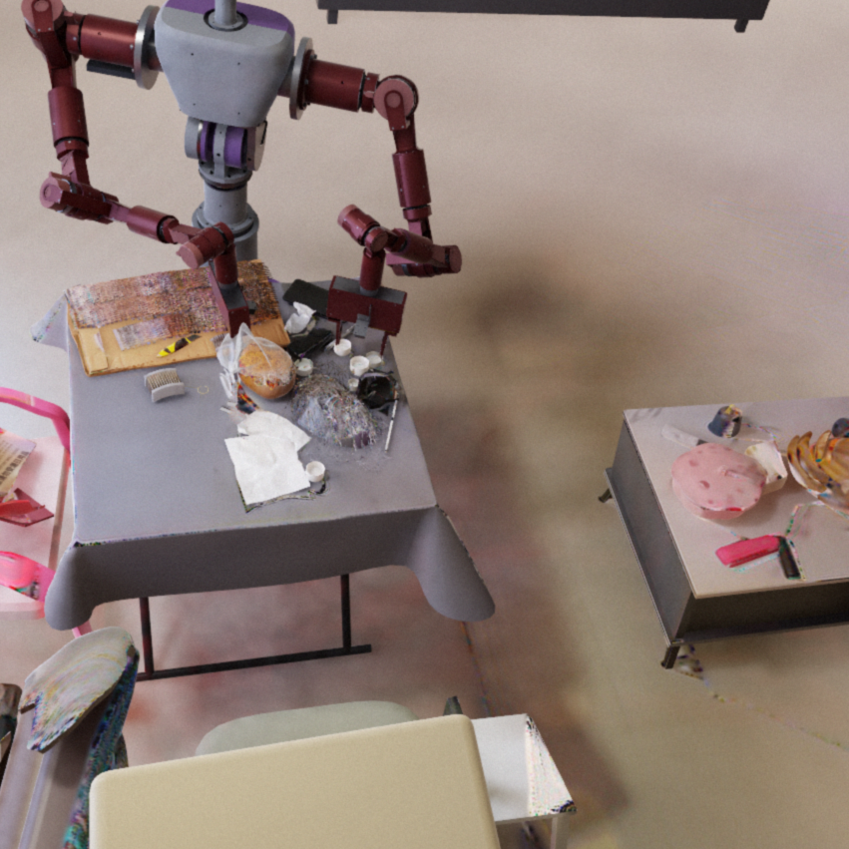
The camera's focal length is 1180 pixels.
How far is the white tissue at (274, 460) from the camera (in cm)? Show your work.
Real span: about 13.3 cm
Edges: (235, 473), (297, 453)
Span in pixels = sqrt((297 - 235)^2 + (473 - 453)^2) = 65 px
Depth = focal length * real span / span in pixels = 1180 * 13.3 / 65 = 241.4 cm
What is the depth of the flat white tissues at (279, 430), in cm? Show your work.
Real span: about 14.2 cm
Edges: (245, 419), (309, 440)
Span in pixels = sqrt((309 - 245)^2 + (440 - 419)^2) = 67 px
Depth = focal length * real span / span in pixels = 1180 * 14.2 / 67 = 250.1 cm
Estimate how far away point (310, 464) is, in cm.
244.8
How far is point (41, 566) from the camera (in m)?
2.378
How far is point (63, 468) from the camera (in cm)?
273.4
